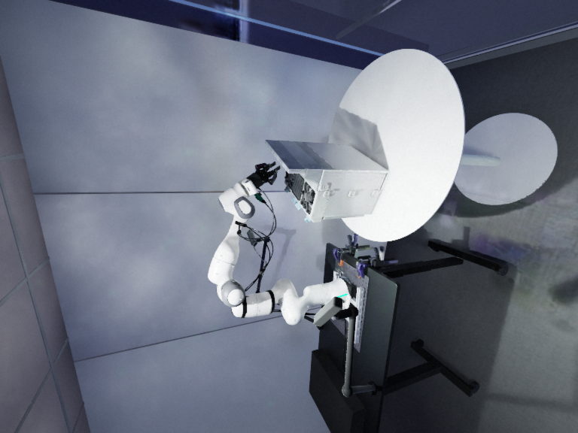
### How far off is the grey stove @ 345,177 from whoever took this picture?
1.09 metres

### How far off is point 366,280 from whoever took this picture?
1.29 metres

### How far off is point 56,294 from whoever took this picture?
1.56 metres

